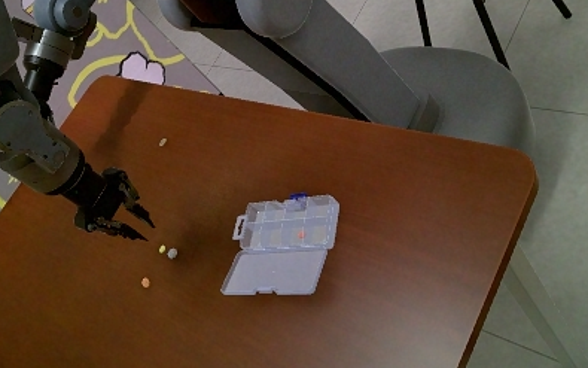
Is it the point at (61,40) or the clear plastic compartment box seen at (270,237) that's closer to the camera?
The clear plastic compartment box seen at (270,237).
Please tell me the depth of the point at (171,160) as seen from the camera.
~103 centimetres.
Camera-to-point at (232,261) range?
~84 centimetres.
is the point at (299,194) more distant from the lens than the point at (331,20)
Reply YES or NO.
NO.
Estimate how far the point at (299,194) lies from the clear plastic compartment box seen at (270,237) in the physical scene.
~7 centimetres.
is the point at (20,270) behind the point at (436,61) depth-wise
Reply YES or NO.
NO.
